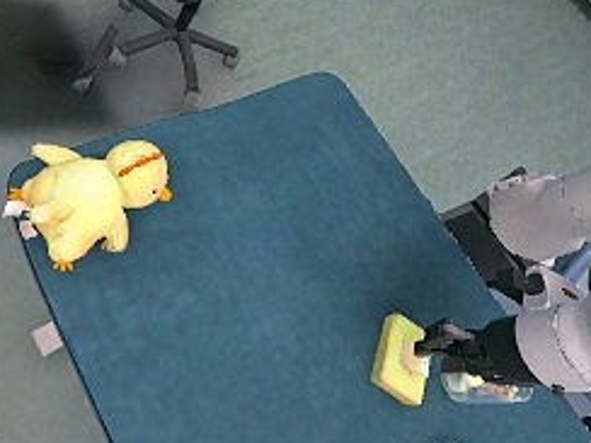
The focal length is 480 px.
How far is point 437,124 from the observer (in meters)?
2.40

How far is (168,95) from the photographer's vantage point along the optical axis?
1.67m

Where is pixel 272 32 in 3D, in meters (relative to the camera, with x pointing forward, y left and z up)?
(2.068, 0.101, 0.846)

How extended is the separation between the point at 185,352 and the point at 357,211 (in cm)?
41.0

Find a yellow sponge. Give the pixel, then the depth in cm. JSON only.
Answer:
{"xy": [391, 383], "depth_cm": 79.6}

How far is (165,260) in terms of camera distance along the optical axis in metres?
0.69

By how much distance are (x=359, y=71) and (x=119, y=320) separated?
1.91 m

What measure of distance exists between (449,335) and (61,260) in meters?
0.49

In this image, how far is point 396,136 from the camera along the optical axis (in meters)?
2.23

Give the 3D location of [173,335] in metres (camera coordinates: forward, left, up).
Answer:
(0.667, 0.171, -0.154)

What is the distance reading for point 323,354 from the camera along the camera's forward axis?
0.79 meters

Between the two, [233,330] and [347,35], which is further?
[347,35]

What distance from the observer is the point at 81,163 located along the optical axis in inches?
22.48

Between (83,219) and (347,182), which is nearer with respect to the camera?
(83,219)

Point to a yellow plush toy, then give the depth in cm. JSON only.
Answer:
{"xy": [61, 206], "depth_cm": 54.0}

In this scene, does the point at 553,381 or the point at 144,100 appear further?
the point at 144,100

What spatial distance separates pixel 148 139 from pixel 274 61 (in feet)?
4.58

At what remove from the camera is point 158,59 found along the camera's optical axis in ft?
5.57

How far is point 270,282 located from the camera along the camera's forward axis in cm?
77.6
